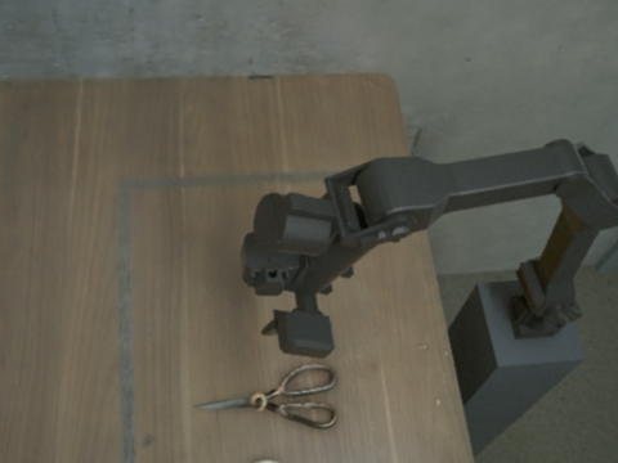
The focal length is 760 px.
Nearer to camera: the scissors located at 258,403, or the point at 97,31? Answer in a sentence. Of the scissors located at 258,403 and the point at 97,31, the camera is closer to the scissors located at 258,403.
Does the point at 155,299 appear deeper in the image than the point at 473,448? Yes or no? no
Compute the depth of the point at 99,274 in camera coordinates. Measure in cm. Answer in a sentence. The camera sees the point at 99,274 at a depth of 115.2 centimetres.
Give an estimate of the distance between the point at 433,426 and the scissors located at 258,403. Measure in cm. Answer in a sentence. The straight-line distance between the point at 433,426 and the scissors located at 258,403 is 25.1 centimetres.
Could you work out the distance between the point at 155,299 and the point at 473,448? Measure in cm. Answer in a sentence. The vector from the point at 155,299 to the point at 473,448 has a length of 82.0 centimetres.
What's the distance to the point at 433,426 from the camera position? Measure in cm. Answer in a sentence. In camera coordinates, the point at 433,426 has a depth of 107.9 centimetres.
